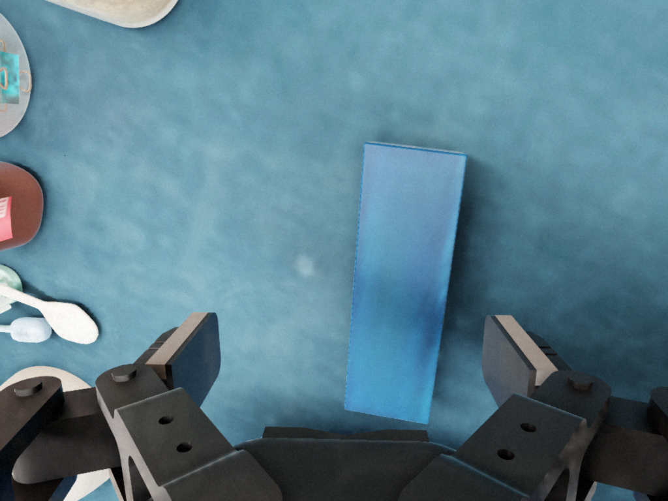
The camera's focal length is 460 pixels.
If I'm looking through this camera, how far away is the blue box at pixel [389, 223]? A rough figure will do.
around 25cm
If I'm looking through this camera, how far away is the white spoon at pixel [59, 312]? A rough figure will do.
around 35cm
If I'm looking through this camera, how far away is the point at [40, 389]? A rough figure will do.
around 10cm
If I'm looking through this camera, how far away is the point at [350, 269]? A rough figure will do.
around 30cm
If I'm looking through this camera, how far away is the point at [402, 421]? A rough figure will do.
around 32cm
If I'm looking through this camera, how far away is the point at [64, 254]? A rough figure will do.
around 34cm
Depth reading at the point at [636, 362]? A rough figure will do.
around 27cm
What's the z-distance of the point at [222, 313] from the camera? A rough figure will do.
around 33cm
